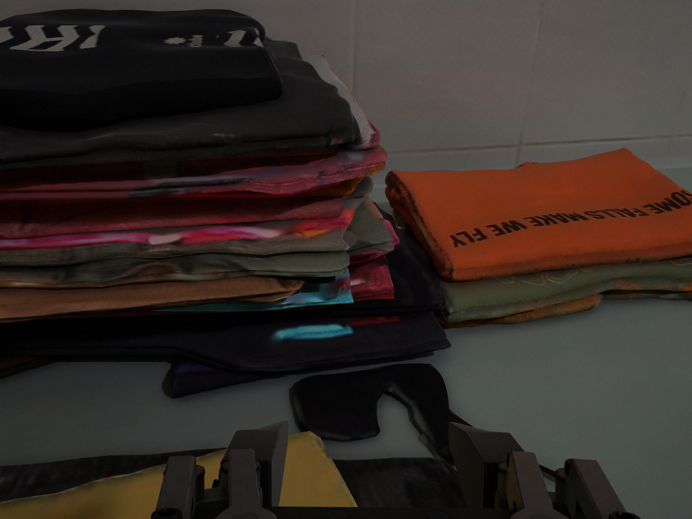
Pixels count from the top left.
> How far off is the folded garment at (25, 250) from whoever took this picture?
a) 148.3 cm
b) 21.8 cm
c) 41.4 cm
d) 78.3 cm
c) 41.4 cm
> Find the real distance, not the image one, between the folded garment at (25, 250) and the black bra at (317, 401).
a) 20.4 cm
b) 13.1 cm
a) 20.4 cm
> How far is the black bra at (317, 401) from me, looking through this camera?
a) 70.1 cm
b) 45.0 cm
b) 45.0 cm
> Could you estimate how far the spot at (635, 188) is from the camera?
a) 62.6 cm
b) 13.8 cm
c) 29.3 cm
a) 62.6 cm
> I need the actual distance from the spot at (152, 343) to the spot at (620, 403), not the on-screen one.
a) 136.3 cm
b) 66.0 cm
c) 31.9 cm
c) 31.9 cm
> Which one is closer up, the spot at (674, 496) or the spot at (508, 144)?
a) the spot at (508, 144)
b) the spot at (674, 496)
b) the spot at (674, 496)
> Tell me the distance between the camera and the spot at (152, 343).
a) 46.7 cm
b) 81.9 cm
a) 46.7 cm
